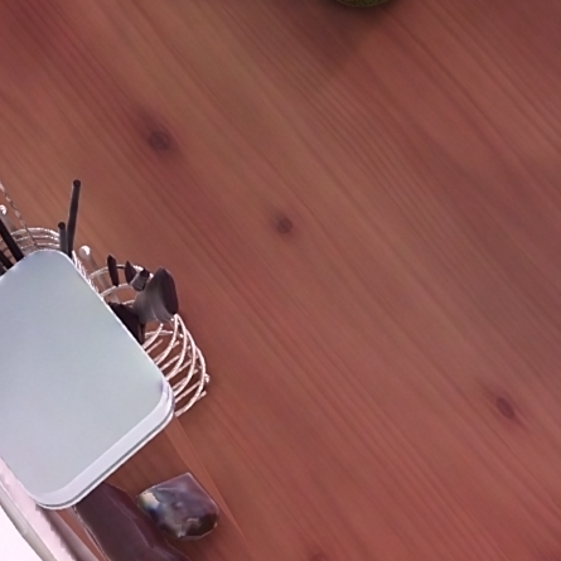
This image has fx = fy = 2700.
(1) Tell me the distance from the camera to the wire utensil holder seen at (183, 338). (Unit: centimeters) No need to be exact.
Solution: About 175 centimetres from the camera.
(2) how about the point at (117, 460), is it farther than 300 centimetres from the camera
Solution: no
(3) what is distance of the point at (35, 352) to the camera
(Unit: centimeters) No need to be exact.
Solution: Looks like 154 centimetres.
